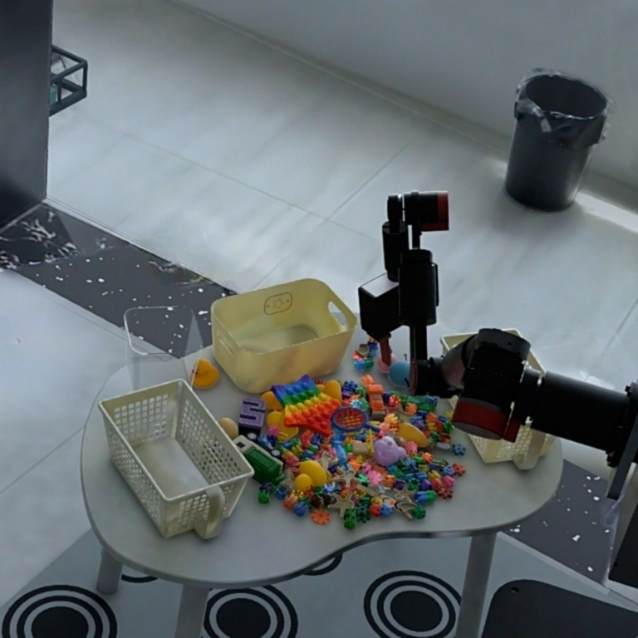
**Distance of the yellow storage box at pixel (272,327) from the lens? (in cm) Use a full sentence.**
The yellow storage box at pixel (272,327) appears at a camera distance of 260 cm.

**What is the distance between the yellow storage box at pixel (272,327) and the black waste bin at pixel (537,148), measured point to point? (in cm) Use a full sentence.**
As the crow flies, the yellow storage box at pixel (272,327) to the black waste bin at pixel (537,148) is 152 cm.

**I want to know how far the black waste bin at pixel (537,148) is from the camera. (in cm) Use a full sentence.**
The camera is separated from the black waste bin at pixel (537,148) by 387 cm.

